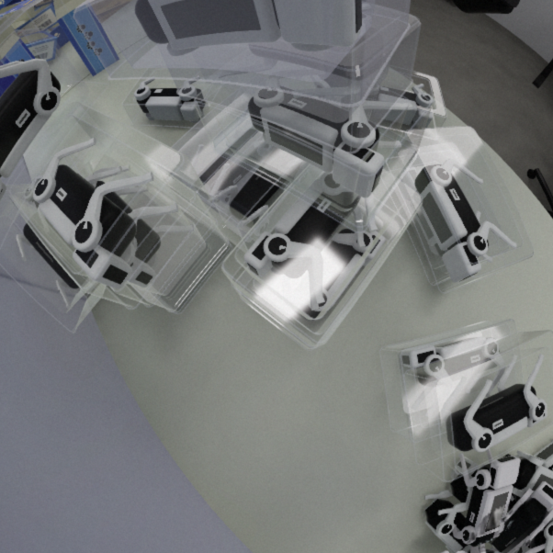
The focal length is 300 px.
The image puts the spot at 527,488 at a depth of 7 inches.
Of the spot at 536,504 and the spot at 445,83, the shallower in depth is the spot at 536,504.
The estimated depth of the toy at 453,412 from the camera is 7 inches.
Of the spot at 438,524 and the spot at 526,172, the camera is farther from the spot at 526,172.
